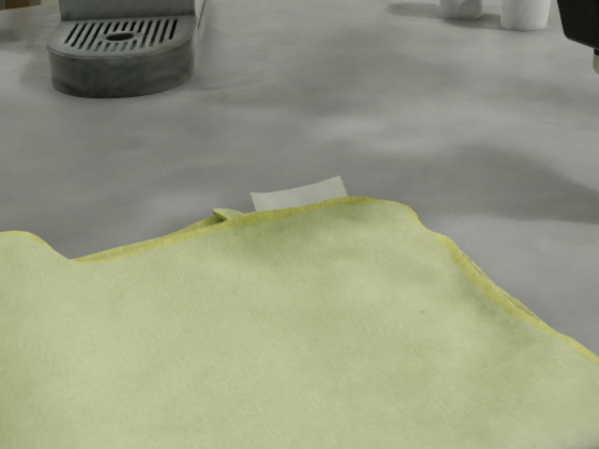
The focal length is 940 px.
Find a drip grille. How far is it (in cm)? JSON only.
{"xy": [180, 36], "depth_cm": 67.6}
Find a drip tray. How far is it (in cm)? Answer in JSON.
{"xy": [85, 72], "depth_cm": 64.9}
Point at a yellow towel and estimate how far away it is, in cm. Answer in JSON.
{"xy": [381, 334], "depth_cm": 36.1}
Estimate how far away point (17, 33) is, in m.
0.82
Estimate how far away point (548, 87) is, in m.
0.64
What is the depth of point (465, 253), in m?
0.44
